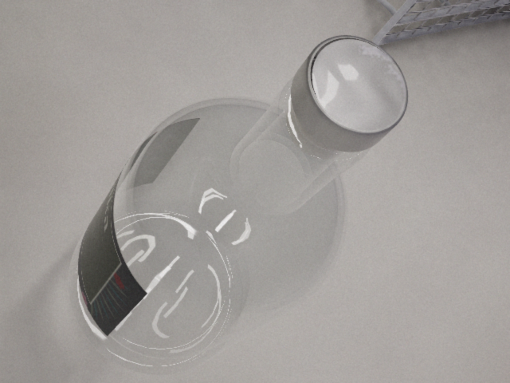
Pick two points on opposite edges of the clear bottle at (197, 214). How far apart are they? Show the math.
True span ≈ 8.5 cm
Opposite edges: (132, 154), (297, 307)
Apparent span = √((297 − 132)² + (307 − 154)²) = 225 px
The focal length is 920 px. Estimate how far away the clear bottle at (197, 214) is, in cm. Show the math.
Depth = focal length × true span / apparent span = 920 × 8.5 / 225 = 34.8 cm
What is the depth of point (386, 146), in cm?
56.4
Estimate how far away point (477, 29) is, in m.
0.622
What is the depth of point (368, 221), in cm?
54.1
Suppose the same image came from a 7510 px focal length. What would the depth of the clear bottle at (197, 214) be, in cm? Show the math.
Depth = focal length × true span / apparent span = 7510 × 8.5 / 225 = 283.7 cm
